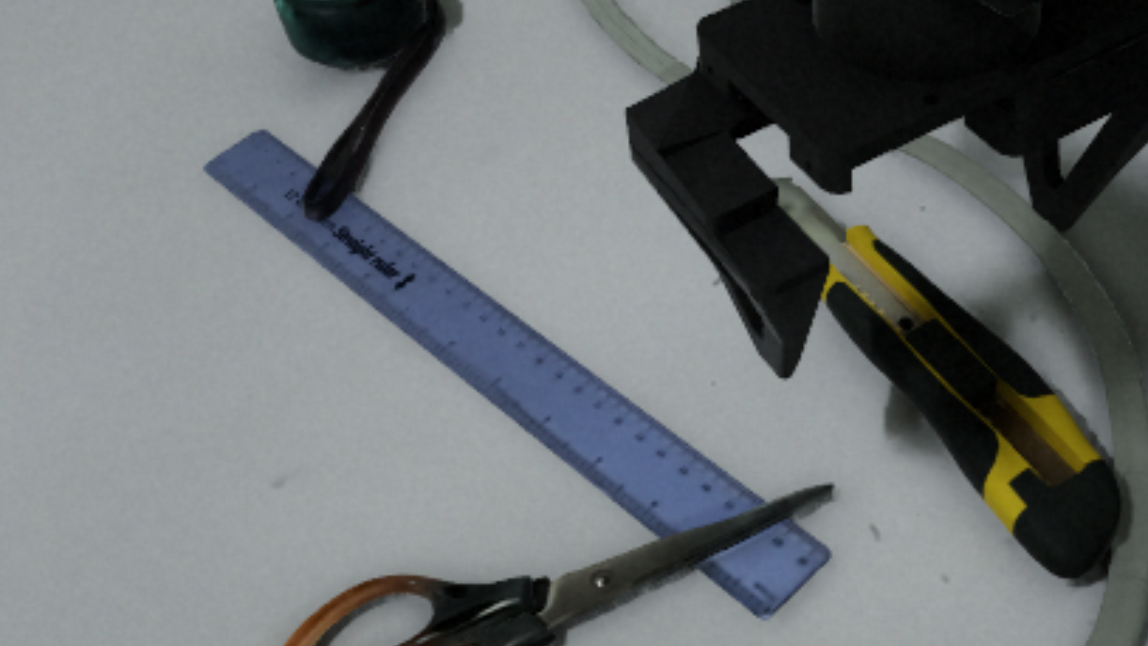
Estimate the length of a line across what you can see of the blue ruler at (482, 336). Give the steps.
Actual span ≈ 3.2 cm
Edge pixels: (454, 375), (504, 307)
Span in the image = √((504 - 454)² + (375 - 307)²) = 84 px
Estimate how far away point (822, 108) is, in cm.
34.2
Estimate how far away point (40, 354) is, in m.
0.53
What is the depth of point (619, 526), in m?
0.46
